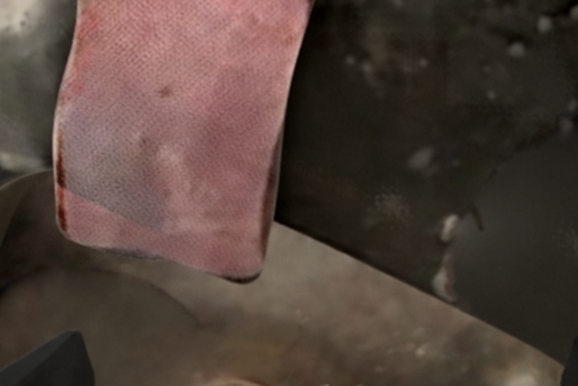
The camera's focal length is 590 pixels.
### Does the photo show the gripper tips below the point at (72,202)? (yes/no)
Yes

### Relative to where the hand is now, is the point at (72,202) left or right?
left

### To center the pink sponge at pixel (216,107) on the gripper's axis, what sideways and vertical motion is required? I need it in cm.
left by 3.1, up by 2.4

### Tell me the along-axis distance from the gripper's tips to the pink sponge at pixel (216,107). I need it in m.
0.074

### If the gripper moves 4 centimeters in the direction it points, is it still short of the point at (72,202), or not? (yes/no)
Yes

